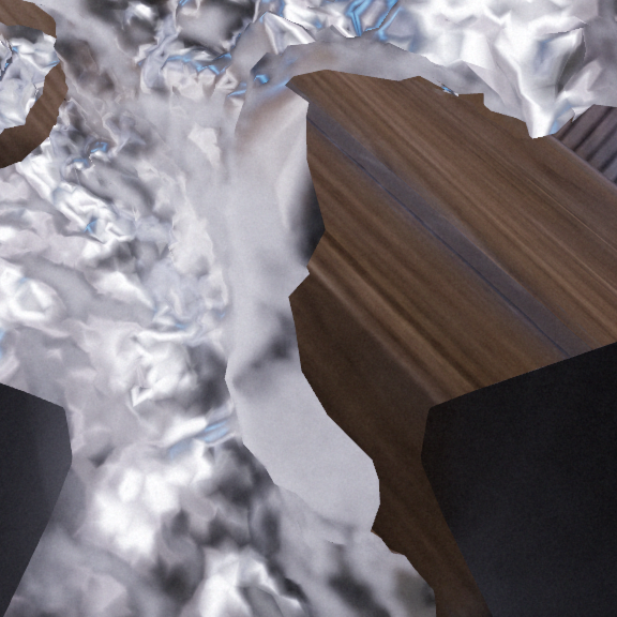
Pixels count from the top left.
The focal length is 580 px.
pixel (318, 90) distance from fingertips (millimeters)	262
